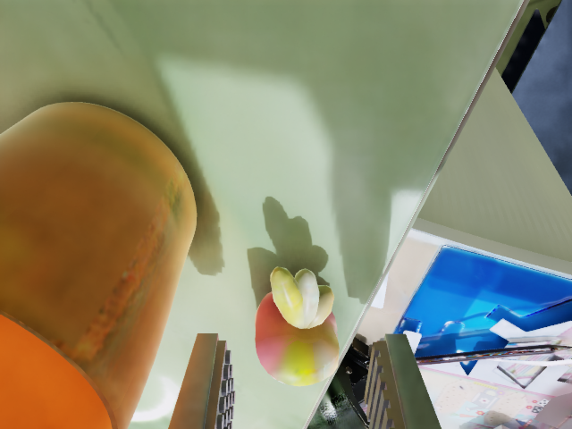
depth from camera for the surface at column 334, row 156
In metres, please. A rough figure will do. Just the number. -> 0.11
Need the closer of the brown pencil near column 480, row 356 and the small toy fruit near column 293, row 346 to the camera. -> small toy fruit
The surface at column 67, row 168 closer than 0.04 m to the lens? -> No
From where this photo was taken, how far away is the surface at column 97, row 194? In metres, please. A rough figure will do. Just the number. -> 0.08
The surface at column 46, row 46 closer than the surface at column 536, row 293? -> Yes
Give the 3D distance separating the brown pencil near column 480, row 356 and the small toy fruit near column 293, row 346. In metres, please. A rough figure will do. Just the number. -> 0.36
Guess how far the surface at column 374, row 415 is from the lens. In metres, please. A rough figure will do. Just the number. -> 0.11
